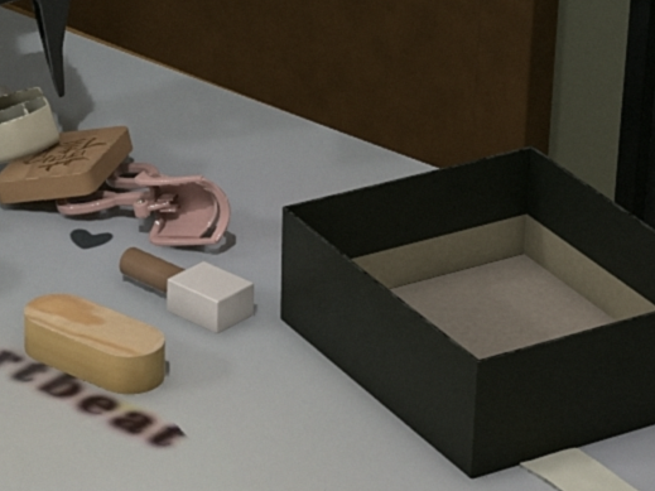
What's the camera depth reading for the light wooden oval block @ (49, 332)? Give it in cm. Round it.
170 centimetres.
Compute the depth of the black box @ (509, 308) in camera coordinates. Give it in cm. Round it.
178 centimetres.
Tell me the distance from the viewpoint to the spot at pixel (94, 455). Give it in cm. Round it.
163 centimetres.
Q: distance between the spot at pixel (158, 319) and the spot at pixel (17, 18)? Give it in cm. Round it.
42 centimetres.
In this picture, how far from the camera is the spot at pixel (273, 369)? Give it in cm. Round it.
172 centimetres.
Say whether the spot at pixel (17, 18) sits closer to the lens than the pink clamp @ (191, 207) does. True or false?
False.
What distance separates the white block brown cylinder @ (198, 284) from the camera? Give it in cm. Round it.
175 centimetres.
